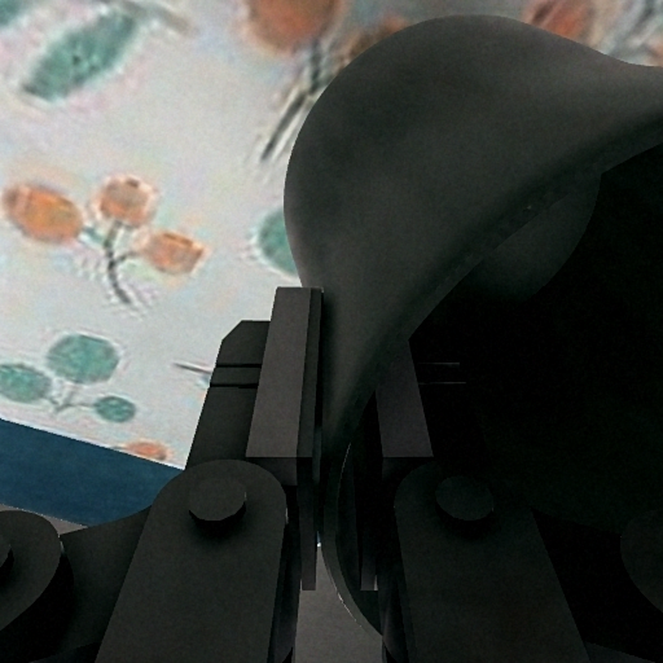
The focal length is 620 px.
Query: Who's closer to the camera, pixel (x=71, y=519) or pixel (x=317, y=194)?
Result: pixel (x=317, y=194)
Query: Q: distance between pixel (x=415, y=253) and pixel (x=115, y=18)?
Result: about 6.6 inches
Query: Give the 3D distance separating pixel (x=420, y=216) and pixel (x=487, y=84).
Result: about 1.3 inches
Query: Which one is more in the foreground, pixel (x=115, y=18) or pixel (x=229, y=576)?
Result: pixel (x=229, y=576)
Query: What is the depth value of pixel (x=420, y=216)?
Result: about 2.6 inches
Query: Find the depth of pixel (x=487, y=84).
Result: about 3.4 inches
